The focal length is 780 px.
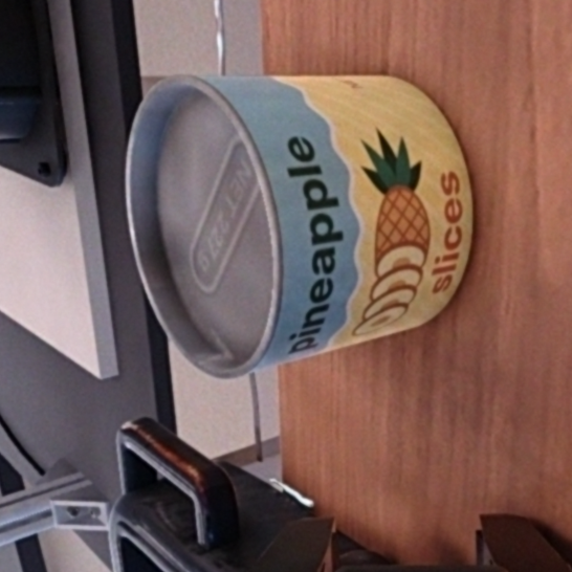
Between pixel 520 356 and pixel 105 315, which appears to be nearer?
pixel 520 356

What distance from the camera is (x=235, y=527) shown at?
25.0 cm

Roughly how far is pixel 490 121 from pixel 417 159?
0.02 meters

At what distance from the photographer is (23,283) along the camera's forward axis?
472 mm

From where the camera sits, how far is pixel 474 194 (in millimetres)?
183

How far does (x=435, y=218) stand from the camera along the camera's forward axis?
0.18m

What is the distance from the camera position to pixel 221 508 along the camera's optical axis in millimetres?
245

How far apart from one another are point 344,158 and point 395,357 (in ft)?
0.23

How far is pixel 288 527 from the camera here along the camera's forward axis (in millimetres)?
183

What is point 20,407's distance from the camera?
0.58 metres

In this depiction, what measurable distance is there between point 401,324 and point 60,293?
0.897ft

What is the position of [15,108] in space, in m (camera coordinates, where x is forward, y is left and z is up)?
(0.366, 0.115, 0.074)

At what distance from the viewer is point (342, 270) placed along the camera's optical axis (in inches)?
6.43

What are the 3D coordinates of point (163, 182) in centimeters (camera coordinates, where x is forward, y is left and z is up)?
(20.2, 2.9, 2.5)

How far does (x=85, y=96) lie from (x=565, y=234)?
264mm

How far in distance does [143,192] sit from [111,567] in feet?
1.16

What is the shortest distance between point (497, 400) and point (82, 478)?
36.4cm

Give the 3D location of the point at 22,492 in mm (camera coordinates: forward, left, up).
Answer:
(475, 155, -124)

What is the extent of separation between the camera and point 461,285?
0.625 feet
